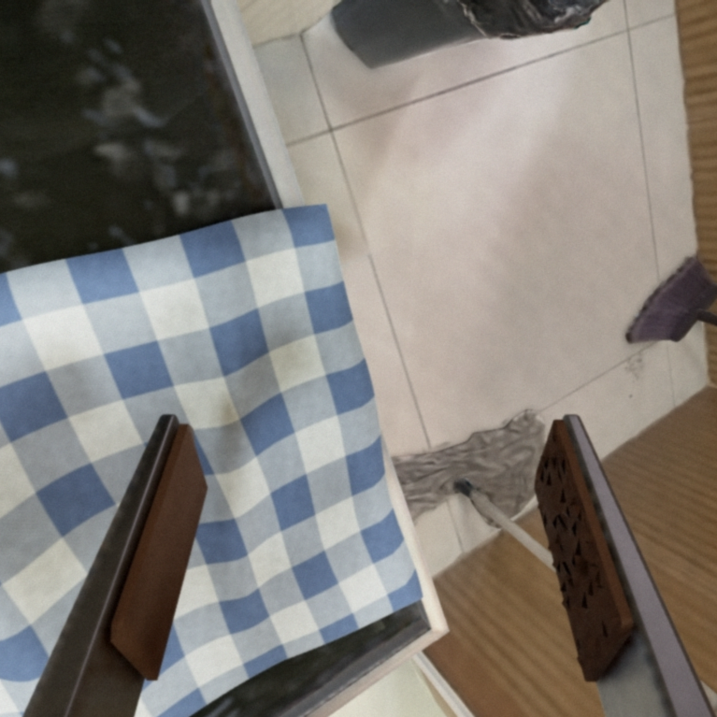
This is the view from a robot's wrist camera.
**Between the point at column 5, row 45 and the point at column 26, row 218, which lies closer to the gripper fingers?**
The point at column 26, row 218.

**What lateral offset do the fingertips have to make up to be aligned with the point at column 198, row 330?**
Left by 6.0 cm.

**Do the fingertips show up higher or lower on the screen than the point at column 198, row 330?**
Lower.

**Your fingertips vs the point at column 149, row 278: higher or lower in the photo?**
Lower.

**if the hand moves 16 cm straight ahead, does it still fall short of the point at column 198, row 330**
No.

